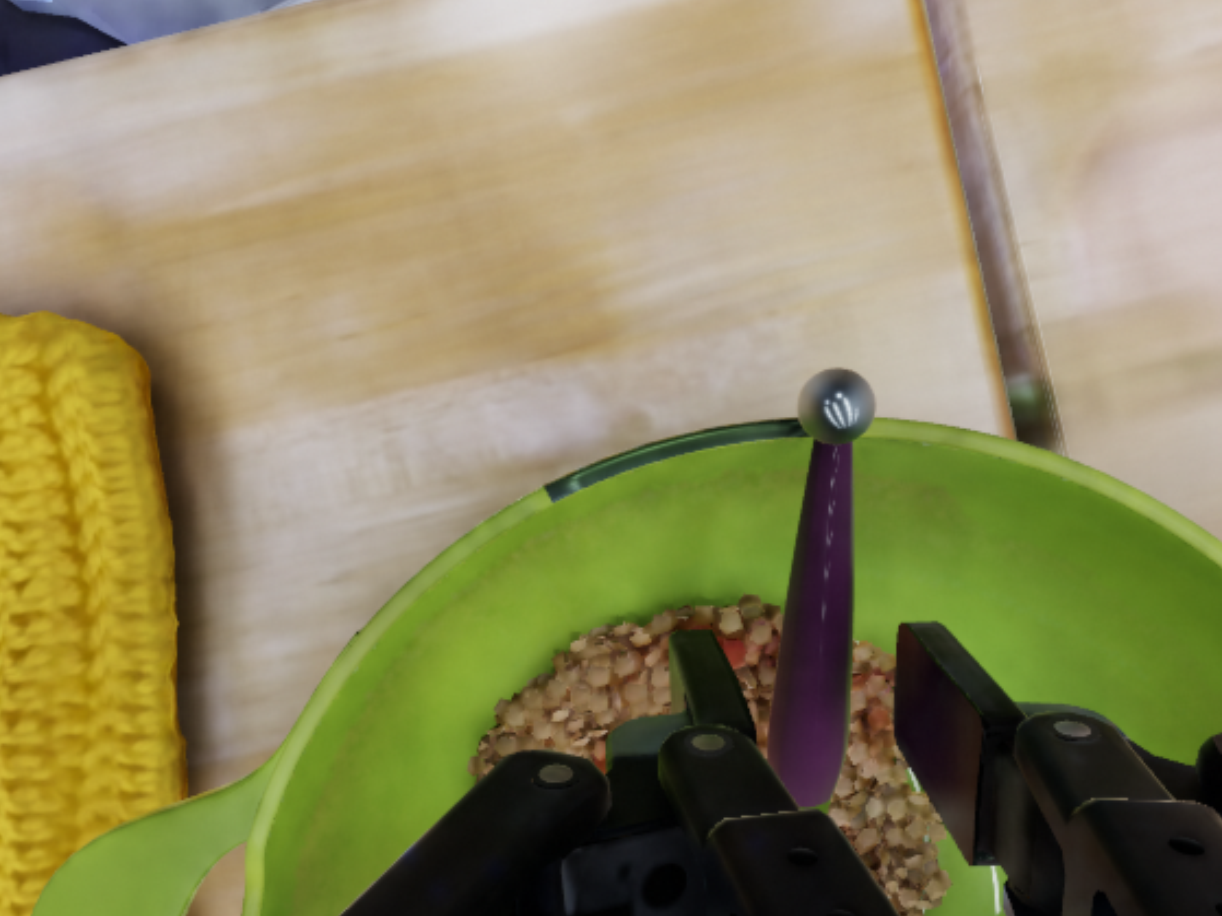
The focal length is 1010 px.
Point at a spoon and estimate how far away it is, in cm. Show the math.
Pixel: (801, 696)
Edges: (787, 586), (854, 592)
Apparent size = √((854 − 787)² + (592 − 586)²) = 67 px
Actual size ≈ 1.1 cm
Distance from the camera = focal length × actual size / apparent size = 1010 × 1.1 / 67 = 16.6 cm
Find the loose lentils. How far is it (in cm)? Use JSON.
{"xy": [549, 729], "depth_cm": 22.4}
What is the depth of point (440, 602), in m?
0.183
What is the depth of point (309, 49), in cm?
24.4
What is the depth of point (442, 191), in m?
0.244
